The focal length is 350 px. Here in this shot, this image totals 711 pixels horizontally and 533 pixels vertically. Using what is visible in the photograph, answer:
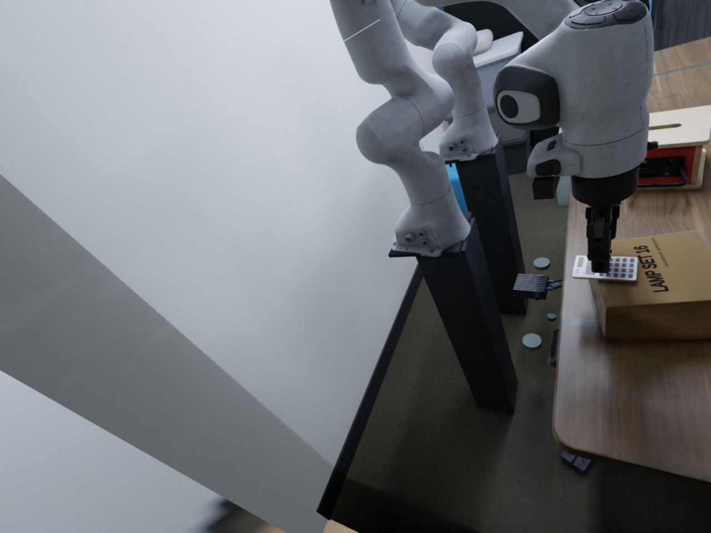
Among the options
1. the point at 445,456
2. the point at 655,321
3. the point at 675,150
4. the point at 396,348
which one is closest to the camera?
the point at 655,321

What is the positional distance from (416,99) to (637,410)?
0.664 metres

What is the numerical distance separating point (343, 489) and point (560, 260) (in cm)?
153.0

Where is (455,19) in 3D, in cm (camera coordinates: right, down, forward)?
(30.5, -75.3, 107.0)

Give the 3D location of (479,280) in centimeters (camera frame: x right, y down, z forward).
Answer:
(35.8, 3.9, 101.2)

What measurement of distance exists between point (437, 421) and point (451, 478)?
224 mm

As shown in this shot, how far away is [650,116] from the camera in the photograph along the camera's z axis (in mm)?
805

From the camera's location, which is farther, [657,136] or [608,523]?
[608,523]

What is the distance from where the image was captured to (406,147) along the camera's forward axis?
0.753 meters

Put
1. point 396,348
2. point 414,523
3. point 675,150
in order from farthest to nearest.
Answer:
point 396,348 → point 414,523 → point 675,150

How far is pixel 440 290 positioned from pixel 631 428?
23.37 inches

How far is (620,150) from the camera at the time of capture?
411 mm

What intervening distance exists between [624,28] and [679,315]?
404 mm

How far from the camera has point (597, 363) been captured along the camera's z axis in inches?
22.31

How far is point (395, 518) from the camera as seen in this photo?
128.8 cm

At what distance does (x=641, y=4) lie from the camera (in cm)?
35.0

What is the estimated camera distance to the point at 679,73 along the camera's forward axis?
1095 mm

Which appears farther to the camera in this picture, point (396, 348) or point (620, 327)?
point (396, 348)

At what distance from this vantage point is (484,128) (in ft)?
3.911

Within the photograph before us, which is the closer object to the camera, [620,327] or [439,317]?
[620,327]

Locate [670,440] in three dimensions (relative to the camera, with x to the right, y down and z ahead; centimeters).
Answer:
(41.2, 22.8, 46.0)

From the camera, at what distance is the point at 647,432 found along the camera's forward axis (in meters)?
0.475

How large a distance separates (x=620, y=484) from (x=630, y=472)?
5.3 centimetres
